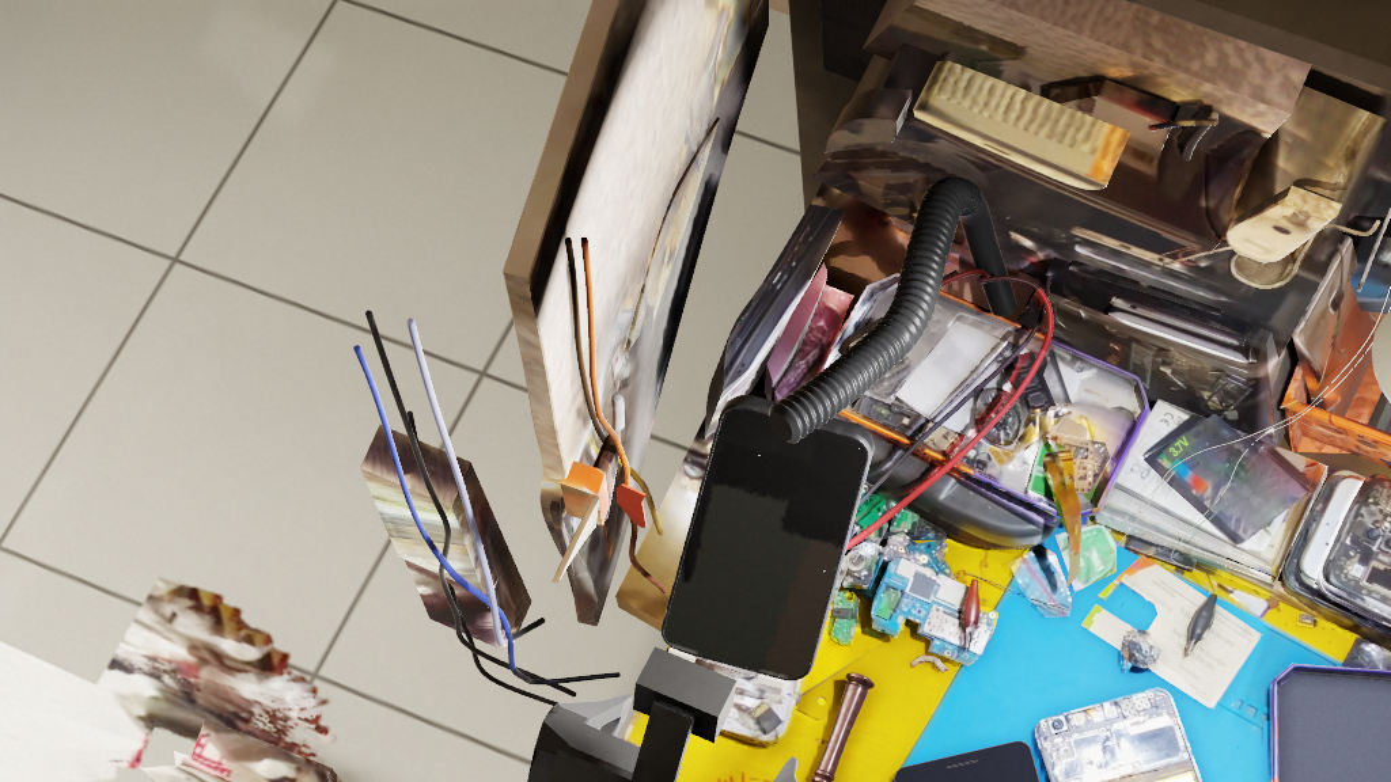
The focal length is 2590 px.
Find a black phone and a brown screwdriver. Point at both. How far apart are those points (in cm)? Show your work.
Black phone: at (783, 522), depth ≈ 132.3 cm
Brown screwdriver: at (845, 709), depth ≈ 142.3 cm
Offset in the image plane ≈ 11.4 cm
Depth offset = 142.3 - 132.3 = 10.0 cm
Total distance = sqrt(offset in the image plane^2 + depth offset^2) = sqrt(11.4^2 + 10.0^2) = 15.2 cm
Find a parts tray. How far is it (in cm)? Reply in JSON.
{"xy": [1099, 393], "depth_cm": 144.2}
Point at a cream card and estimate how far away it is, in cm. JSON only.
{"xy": [1206, 657], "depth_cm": 143.0}
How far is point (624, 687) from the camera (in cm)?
216.3
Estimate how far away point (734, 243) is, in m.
2.325
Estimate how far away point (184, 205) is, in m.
2.383
